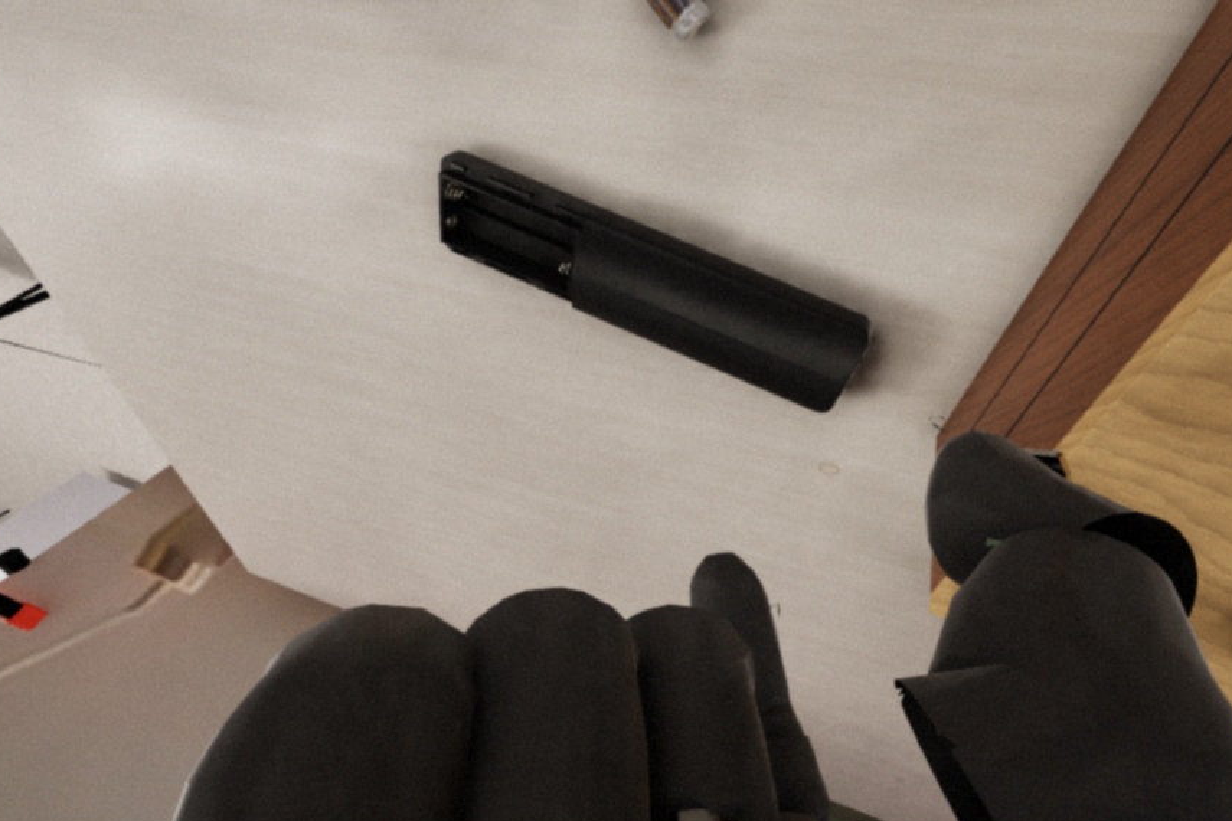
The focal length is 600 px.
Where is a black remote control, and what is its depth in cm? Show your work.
Location: (603, 270)
Edges: (439, 198), (855, 370)
Span in the image = √((855 − 439)² + (370 − 198)²) = 450 px
True span ≈ 15.0 cm
Depth = focal length × true span / span in the image = 600 × 15.0 / 450 = 20.0 cm
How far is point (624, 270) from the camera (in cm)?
19.0
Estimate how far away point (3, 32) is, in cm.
24.1
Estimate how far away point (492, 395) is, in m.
0.274
